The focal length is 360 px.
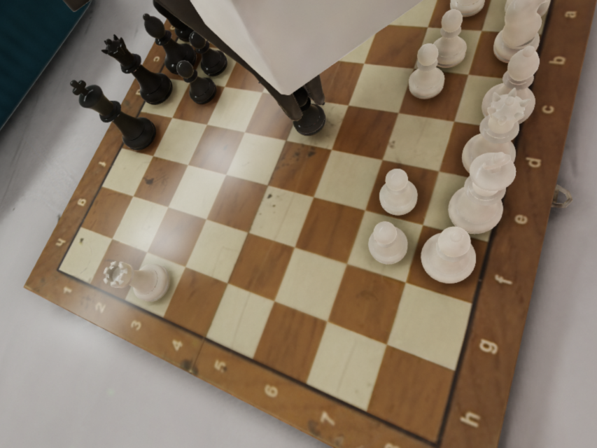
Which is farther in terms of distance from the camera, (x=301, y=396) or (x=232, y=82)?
(x=232, y=82)

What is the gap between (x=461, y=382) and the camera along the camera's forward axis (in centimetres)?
12.7

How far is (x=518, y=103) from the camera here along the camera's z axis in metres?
0.113

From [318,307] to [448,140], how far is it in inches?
3.66

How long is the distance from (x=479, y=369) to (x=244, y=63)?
13.6cm

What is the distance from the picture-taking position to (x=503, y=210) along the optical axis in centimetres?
14.0

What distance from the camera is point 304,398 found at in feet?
0.462

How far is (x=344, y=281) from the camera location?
150 millimetres

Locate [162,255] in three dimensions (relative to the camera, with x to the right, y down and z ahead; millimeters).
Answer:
(-69, 16, 182)

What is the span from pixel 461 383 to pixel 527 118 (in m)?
0.111

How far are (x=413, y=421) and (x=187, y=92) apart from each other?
0.202 metres

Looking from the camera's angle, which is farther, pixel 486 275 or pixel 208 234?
pixel 208 234

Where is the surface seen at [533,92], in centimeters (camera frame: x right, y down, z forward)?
(10.2, -5.7, 15.1)

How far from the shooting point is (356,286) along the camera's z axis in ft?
0.486

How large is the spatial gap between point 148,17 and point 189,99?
44mm

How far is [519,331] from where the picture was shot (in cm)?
12.6

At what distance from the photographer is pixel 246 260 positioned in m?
0.167

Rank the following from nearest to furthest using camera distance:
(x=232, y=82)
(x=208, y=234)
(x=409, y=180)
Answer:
(x=409, y=180) < (x=208, y=234) < (x=232, y=82)

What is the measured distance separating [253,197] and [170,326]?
7.2cm

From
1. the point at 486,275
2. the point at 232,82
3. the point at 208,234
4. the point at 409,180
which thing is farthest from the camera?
the point at 232,82

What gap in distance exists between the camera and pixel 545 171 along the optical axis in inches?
5.51

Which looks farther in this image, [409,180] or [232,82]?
[232,82]

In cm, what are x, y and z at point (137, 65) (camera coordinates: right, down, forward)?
(-8.7, -8.6, 19.5)
